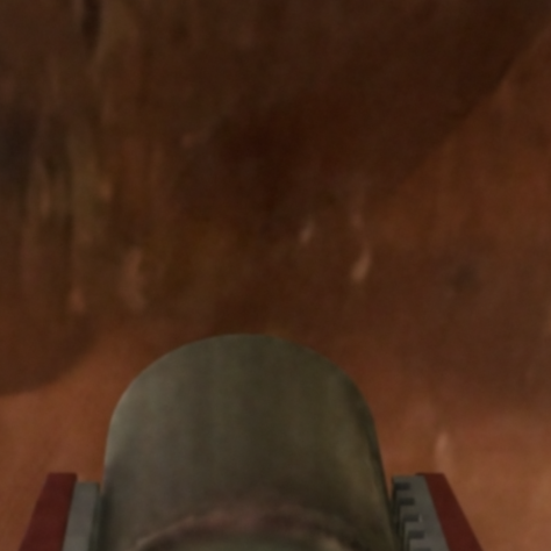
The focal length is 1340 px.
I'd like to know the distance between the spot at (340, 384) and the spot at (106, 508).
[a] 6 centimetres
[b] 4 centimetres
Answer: b
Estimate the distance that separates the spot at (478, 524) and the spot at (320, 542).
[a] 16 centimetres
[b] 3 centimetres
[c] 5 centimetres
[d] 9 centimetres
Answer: d
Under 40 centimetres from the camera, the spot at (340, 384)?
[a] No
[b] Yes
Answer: b
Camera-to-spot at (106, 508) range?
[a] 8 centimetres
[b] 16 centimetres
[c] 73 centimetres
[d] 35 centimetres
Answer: b
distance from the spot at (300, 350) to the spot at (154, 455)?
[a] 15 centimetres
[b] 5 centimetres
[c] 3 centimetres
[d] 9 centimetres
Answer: c
